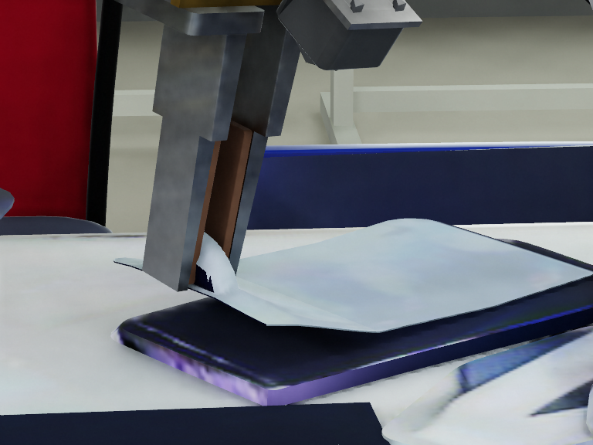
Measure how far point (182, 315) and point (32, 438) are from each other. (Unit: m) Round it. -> 0.09 meters
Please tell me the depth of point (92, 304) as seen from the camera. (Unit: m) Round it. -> 0.64 meters
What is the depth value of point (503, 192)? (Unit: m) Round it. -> 1.37 meters
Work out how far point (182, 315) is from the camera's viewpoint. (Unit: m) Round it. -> 0.61 meters
